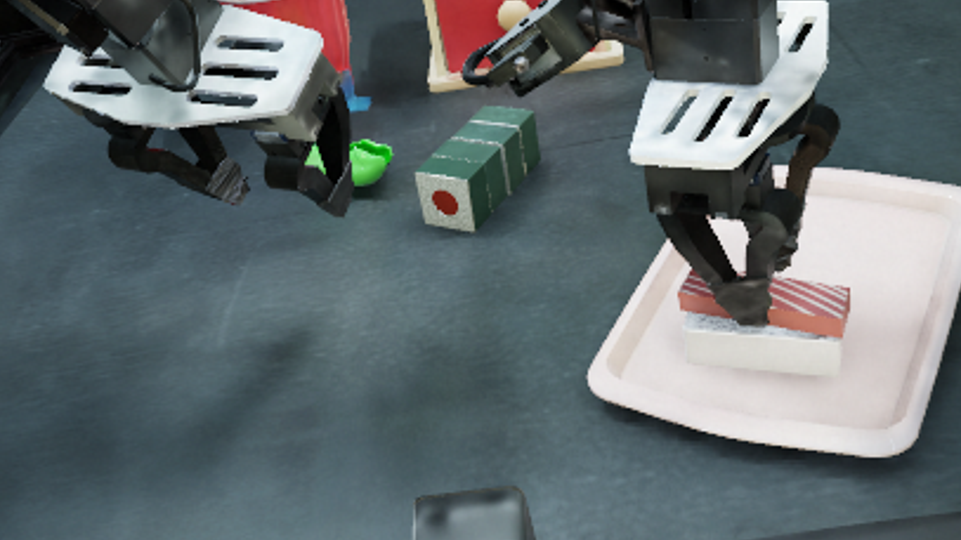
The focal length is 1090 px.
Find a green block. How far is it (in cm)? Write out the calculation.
Location: (482, 135)
Endpoints: (473, 123), (523, 173)
Size in the image = sqrt((523 - 473)^2 + (173 - 123)^2) = 71 px
Physical size: about 4.5 cm
Distance from the camera = focal length * physical size / size in the image = 1090 * 4.5 / 71 = 69.1 cm
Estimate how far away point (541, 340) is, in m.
0.57
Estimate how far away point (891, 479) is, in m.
0.45
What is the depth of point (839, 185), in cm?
62.2
